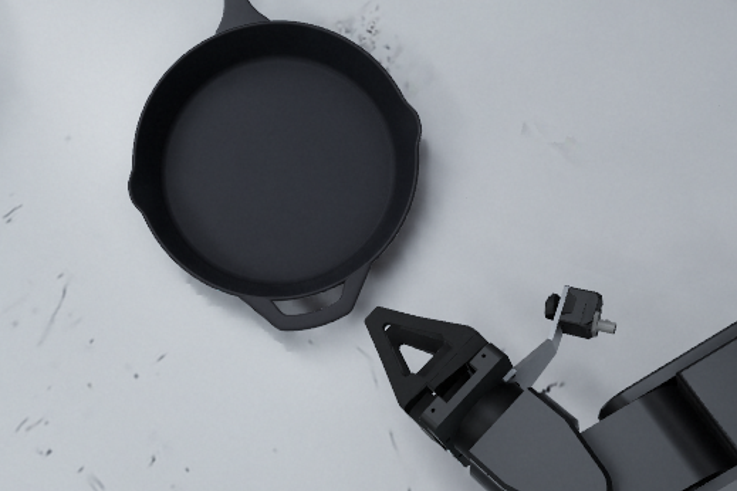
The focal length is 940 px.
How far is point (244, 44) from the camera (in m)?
0.750
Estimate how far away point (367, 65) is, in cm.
73.6
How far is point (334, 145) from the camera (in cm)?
75.5
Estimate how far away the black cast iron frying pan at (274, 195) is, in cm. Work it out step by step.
Actual size ≈ 22.0 cm
Edges: (149, 94), (418, 175)
Apparent size = sqrt((418 - 149)^2 + (175 - 94)^2) = 281 px
Distance = focal length * actual size / apparent size = 940 * 22.0 / 281 = 73.6 cm
